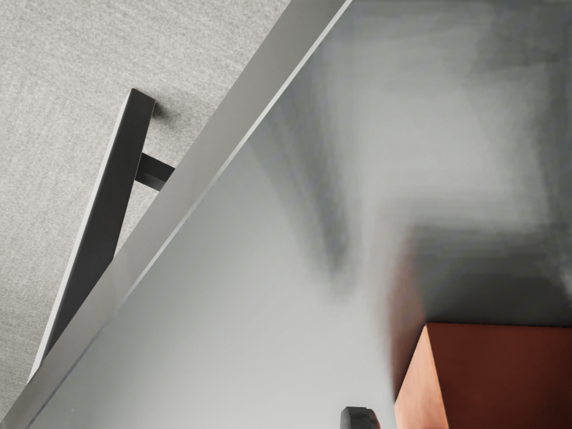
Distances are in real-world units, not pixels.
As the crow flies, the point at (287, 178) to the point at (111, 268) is 0.063 metres.
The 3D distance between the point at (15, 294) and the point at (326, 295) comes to 1.254 metres.
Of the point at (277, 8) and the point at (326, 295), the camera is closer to the point at (326, 295).
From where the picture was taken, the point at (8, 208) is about 1.077 metres away.
